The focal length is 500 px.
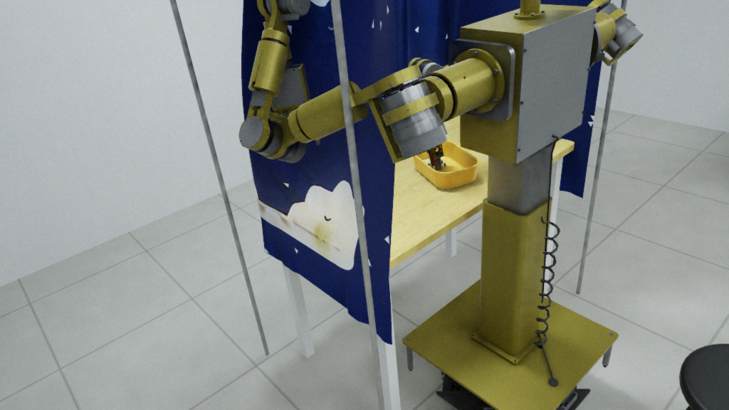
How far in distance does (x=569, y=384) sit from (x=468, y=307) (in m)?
0.423

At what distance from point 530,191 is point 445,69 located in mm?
450

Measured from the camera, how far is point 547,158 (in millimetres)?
1289

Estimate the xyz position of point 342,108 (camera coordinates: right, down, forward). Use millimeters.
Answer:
(-43, -191, 988)

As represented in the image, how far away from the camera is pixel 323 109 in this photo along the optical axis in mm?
1006

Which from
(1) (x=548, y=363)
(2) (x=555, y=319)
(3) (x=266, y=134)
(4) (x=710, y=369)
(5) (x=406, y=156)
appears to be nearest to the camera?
(5) (x=406, y=156)

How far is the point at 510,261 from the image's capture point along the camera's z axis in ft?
4.578

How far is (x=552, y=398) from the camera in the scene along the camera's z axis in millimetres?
1426

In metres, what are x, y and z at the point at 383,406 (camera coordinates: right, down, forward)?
(0.053, 0.566, 1.398)

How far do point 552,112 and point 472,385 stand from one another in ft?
2.717

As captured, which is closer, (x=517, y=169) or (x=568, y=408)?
(x=517, y=169)

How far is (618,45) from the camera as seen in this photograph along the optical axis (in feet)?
4.447

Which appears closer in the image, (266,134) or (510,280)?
(266,134)

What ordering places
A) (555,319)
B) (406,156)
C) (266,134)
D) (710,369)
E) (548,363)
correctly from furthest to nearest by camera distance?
(555,319) > (548,363) > (710,369) > (266,134) > (406,156)

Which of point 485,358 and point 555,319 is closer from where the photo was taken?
point 485,358

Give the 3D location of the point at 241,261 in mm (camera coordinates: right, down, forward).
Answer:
(-445, 205, 1809)

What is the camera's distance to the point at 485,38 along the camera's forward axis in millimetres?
1077

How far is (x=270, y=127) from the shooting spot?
1.085 metres

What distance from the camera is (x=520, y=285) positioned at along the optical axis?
4.640 feet

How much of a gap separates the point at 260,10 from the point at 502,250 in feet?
2.902

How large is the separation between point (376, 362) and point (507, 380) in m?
0.452

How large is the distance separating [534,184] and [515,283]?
0.999 feet

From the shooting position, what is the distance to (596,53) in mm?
1231
